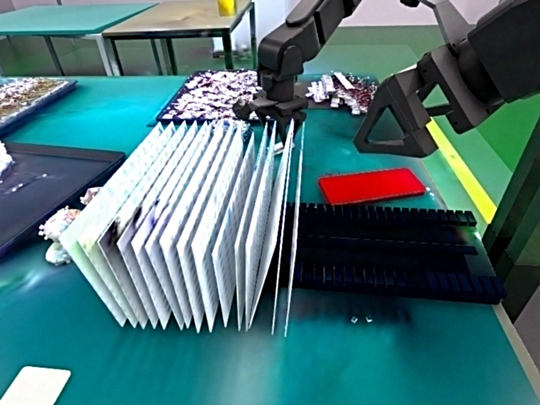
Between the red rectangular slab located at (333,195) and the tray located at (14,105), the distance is 89.5 centimetres.
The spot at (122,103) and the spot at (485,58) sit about 95.7 centimetres from each other.
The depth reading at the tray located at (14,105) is 92.0 centimetres.
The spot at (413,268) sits 44.9 centimetres from the camera.
